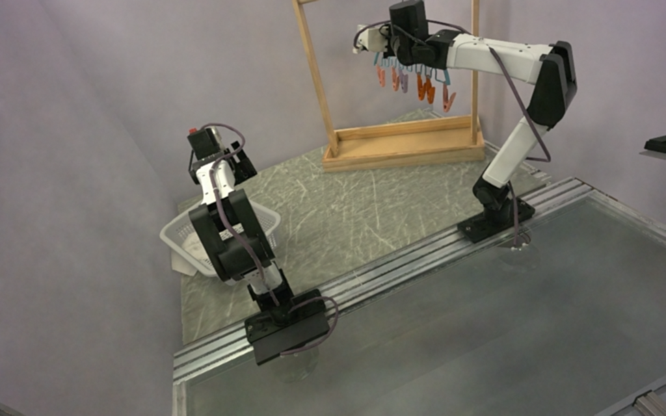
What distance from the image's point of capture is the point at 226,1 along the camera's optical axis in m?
1.150

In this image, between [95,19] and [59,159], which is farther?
[95,19]

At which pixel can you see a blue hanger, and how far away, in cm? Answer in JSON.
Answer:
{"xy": [425, 86], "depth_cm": 96.0}

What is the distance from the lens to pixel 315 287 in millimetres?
945

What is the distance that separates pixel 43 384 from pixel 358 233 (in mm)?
761

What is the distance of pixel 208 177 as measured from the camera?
0.647m

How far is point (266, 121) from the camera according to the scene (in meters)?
1.392

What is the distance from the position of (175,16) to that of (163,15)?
34 millimetres

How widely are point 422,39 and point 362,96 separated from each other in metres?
0.721

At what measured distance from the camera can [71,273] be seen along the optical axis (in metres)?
0.637

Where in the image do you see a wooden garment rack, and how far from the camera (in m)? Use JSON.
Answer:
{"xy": [369, 149], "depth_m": 1.404}

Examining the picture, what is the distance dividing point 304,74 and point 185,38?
42.2cm

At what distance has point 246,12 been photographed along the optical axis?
3.887ft

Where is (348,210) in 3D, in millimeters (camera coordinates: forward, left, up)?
(1153, -52, -7)

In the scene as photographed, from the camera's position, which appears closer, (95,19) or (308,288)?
(308,288)

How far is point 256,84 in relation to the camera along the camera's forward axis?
1310 mm

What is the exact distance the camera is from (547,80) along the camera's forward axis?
0.632m

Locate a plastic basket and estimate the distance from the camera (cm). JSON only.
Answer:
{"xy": [166, 233], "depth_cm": 111.9}

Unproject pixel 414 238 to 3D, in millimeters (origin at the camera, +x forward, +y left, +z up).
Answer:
(992, -228, -84)

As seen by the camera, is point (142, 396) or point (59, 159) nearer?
point (142, 396)
